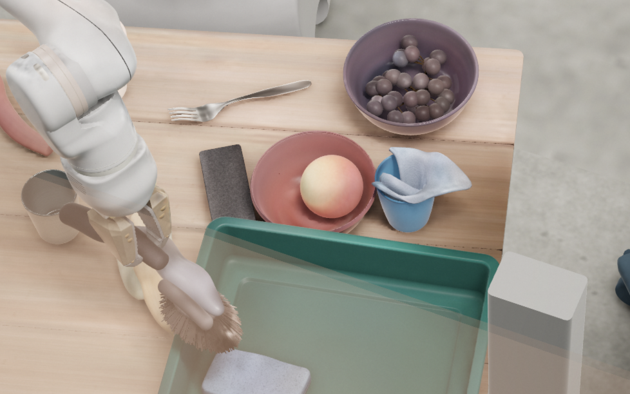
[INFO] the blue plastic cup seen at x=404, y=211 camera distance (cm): 231
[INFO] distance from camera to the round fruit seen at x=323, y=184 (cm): 233
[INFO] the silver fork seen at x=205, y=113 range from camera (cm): 248
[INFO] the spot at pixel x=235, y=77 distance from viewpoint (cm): 251
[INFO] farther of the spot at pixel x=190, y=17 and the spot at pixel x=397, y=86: spot at pixel x=190, y=17
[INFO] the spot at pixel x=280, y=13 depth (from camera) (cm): 287
